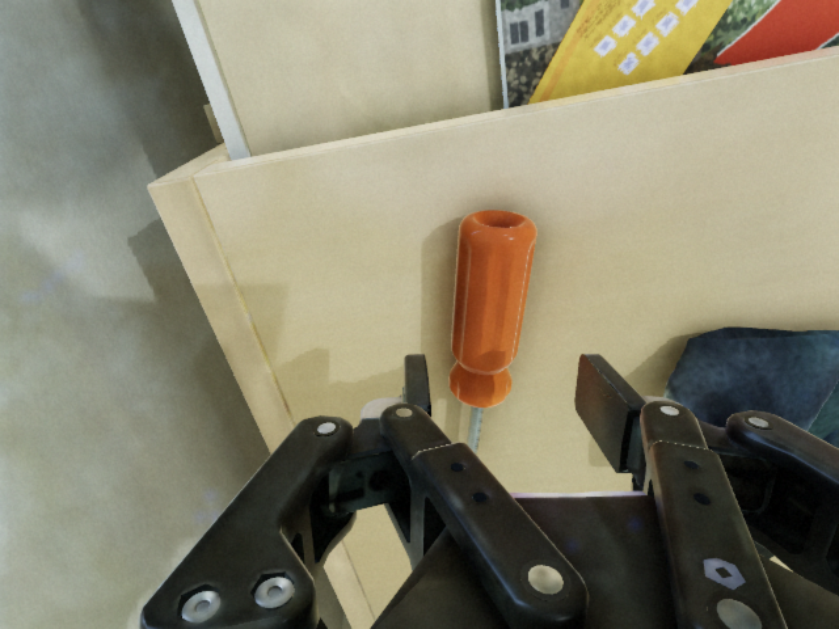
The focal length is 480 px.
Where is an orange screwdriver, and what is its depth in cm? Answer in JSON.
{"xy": [479, 376], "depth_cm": 21.3}
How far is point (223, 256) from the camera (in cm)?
21.0
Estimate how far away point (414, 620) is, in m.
0.07
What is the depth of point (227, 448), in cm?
40.6
